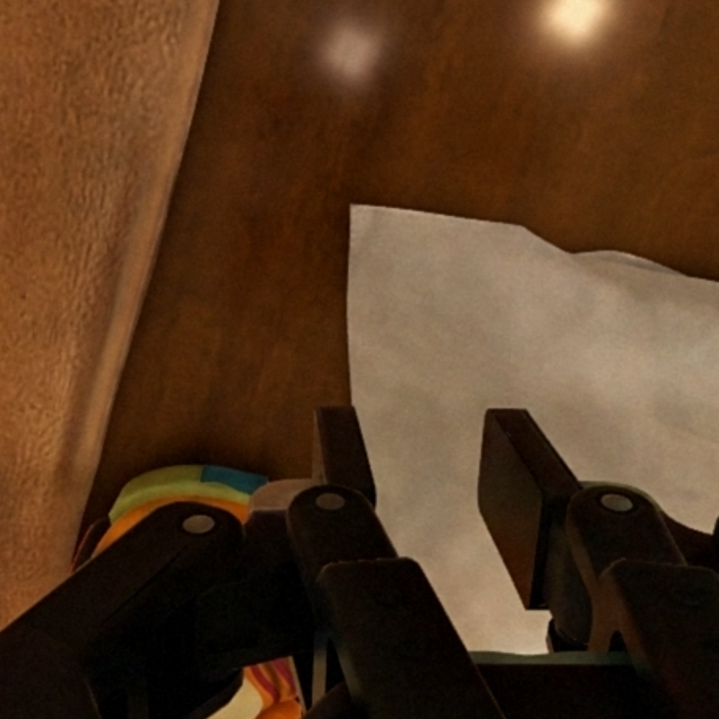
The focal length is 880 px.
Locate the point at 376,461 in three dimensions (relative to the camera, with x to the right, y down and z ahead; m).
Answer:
(0.005, 0.035, 0.301)

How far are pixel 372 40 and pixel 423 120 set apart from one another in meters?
0.027

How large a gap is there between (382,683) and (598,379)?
227mm

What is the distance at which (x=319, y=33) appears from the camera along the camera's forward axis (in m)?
0.266

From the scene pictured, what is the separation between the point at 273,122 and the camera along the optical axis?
0.272 meters

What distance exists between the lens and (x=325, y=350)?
0.957ft

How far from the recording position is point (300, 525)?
0.117 m

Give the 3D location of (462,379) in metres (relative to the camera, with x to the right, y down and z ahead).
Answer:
(0.033, 0.007, 0.292)

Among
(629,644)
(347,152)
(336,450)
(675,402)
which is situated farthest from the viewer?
(675,402)

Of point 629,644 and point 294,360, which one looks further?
point 294,360

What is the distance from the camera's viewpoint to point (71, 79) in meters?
0.255

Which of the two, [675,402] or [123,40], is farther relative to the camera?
[675,402]

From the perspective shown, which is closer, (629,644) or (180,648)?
(629,644)

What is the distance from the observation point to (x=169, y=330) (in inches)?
11.27

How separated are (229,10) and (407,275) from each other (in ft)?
0.309

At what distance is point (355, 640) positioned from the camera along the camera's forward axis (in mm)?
87

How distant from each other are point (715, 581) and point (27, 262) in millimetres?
226

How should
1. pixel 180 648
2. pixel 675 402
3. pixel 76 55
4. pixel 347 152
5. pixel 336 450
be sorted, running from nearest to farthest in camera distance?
1. pixel 180 648
2. pixel 336 450
3. pixel 76 55
4. pixel 347 152
5. pixel 675 402

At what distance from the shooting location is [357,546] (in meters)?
0.112

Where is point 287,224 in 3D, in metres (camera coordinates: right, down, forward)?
(-0.023, -0.042, 0.280)

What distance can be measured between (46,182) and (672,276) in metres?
0.193

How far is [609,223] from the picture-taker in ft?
0.942

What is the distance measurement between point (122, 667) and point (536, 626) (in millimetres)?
248
